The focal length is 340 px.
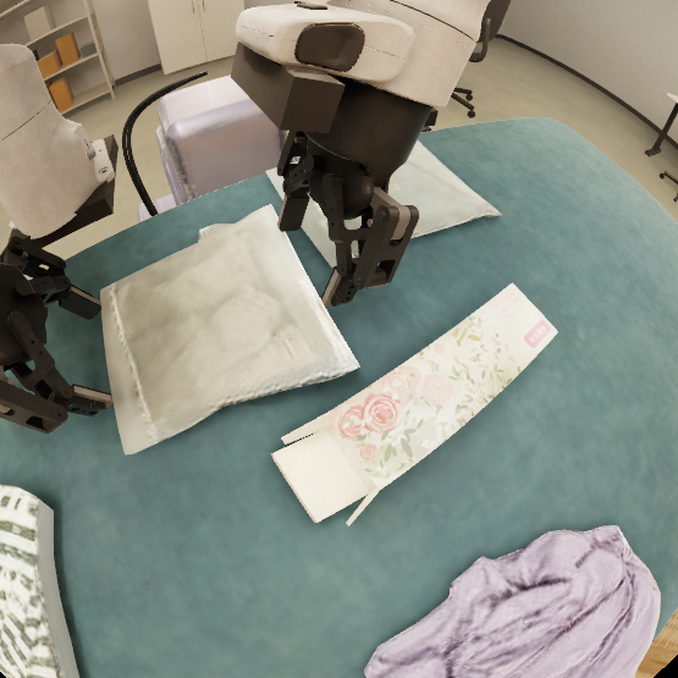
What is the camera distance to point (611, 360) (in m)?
0.272

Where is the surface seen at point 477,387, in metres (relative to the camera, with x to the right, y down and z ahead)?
(0.092, 0.034, 0.214)

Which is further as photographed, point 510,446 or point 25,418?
point 510,446

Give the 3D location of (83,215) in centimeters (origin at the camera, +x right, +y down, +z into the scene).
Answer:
(-32.4, -14.7, 32.5)

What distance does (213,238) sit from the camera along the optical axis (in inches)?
12.04

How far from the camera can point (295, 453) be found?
9.00 inches

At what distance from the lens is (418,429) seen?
20.1 cm

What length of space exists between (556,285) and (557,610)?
1.001ft

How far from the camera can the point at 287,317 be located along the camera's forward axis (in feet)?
0.850

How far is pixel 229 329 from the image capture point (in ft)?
0.833

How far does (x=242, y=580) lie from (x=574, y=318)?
37.4 centimetres

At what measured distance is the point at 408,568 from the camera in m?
0.198

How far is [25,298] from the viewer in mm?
163

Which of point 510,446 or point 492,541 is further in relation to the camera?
point 510,446

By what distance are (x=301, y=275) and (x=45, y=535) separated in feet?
1.038

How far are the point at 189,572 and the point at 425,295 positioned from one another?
11.75 inches
